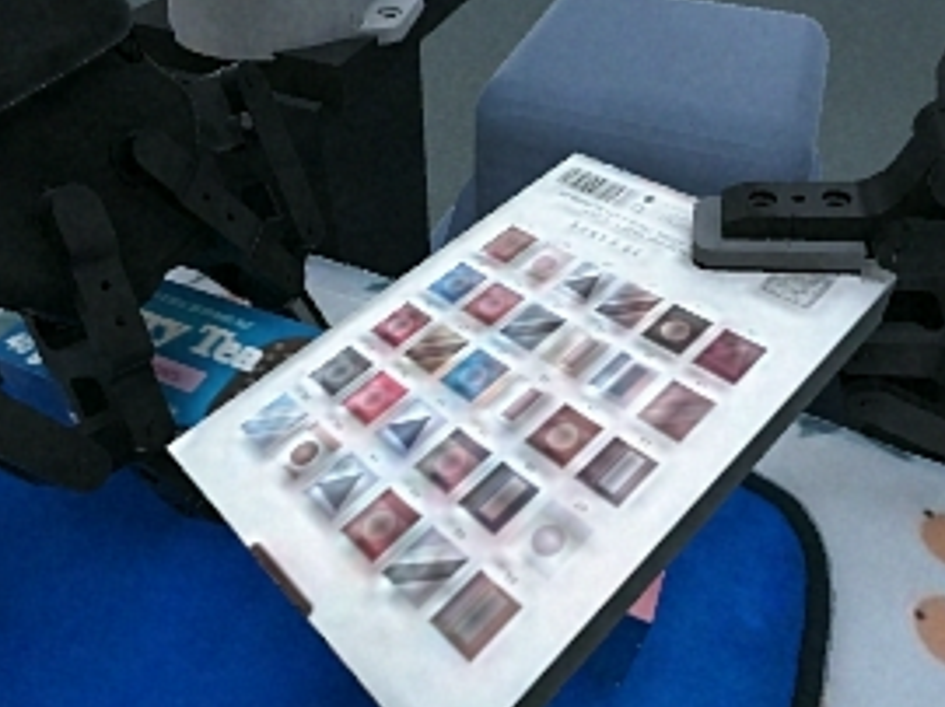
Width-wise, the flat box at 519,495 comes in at 12.3 cm.
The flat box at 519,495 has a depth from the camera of 13.7 cm.
